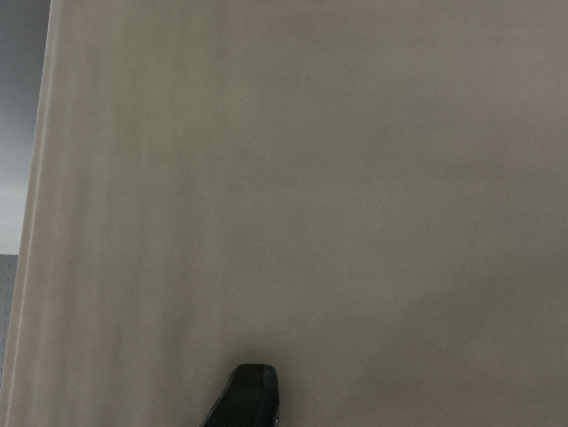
Can you tell how far the point at (72,349) is from the camera, in centimetres?
14.3 centimetres

i need the depth for the point at (340,401)
(Unit: centimetres)
13.0 centimetres

What is the Euclidean distance between the point at (59,174) and the point at (220,214), in centimetres?
4.0 centimetres

Camera distance of the point at (103,374), in centimetres?
13.7 centimetres

Measure the straight-line distance from the point at (103,374) to the point at (81,185). (Unit: centimetres)
3.7 centimetres

